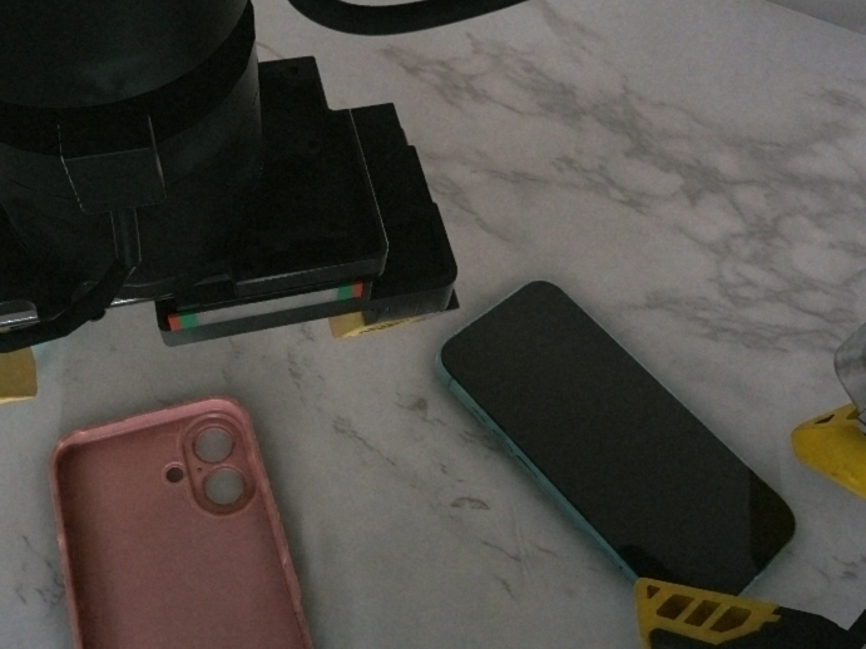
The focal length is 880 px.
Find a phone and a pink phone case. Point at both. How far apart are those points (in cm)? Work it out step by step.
Phone: pixel (731, 528), depth ≈ 33.8 cm
Pink phone case: pixel (201, 559), depth ≈ 31.4 cm
Offset across the image ≈ 19.9 cm
Depth offset = 33.8 - 31.4 = 2.4 cm
Straight-line distance = sqrt(offset across the image^2 + depth offset^2) = sqrt(19.9^2 + 2.4^2) = 20.0 cm
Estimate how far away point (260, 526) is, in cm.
32.3
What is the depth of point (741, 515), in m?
0.341
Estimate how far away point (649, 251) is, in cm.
42.5
